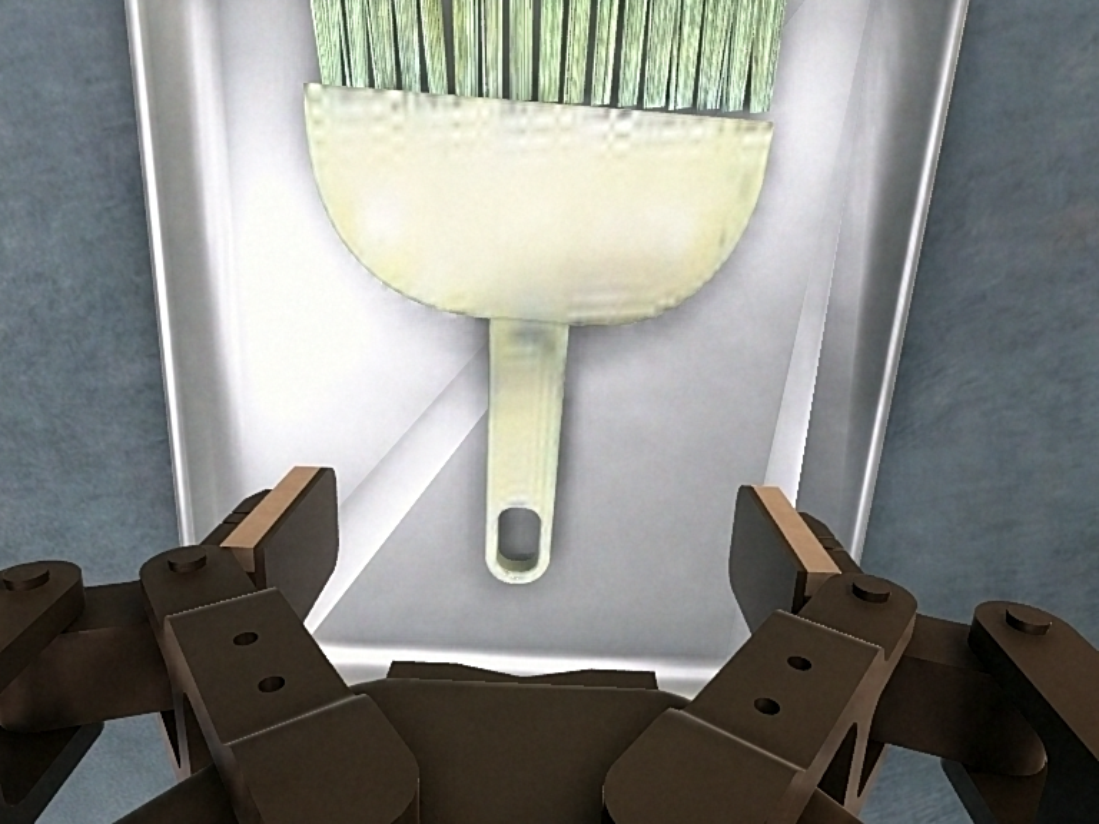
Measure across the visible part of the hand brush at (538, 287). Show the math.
True span ≈ 14.2 cm
Endpoints: (538, 77), (538, 577)
Span in the image = 577 − 77 = 500 px
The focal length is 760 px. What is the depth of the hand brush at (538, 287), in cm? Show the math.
Depth = focal length × true span / span in the image = 760 × 14.2 / 500 = 21.6 cm
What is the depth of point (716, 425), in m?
0.23
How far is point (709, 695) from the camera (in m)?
0.07
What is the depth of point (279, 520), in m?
0.12
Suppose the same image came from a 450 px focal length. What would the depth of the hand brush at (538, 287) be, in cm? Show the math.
Depth = focal length × true span / span in the image = 450 × 14.2 / 500 = 12.8 cm
